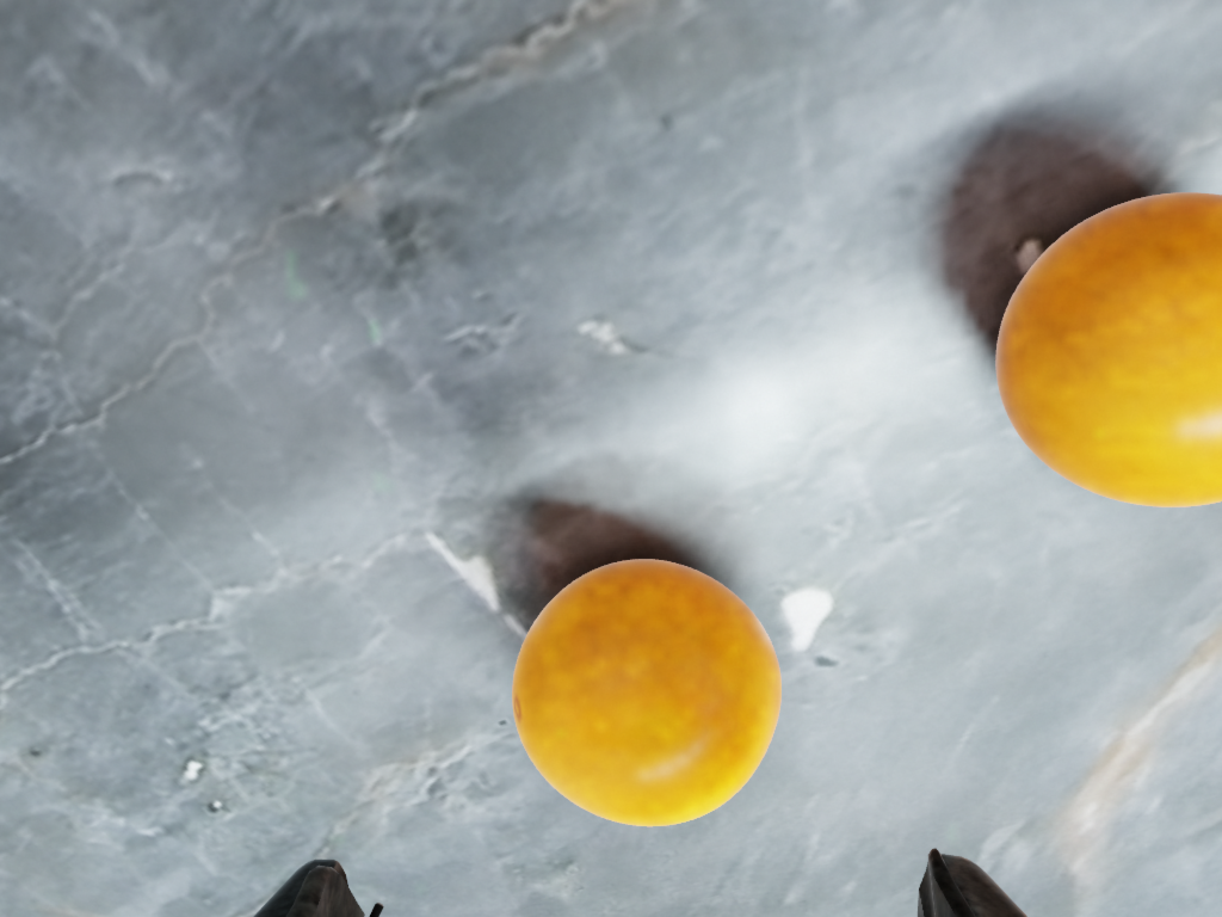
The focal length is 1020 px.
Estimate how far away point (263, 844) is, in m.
0.169
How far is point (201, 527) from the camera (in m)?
0.138
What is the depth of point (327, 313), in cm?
12.3
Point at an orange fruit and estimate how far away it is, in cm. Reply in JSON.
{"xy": [659, 675], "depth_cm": 11.5}
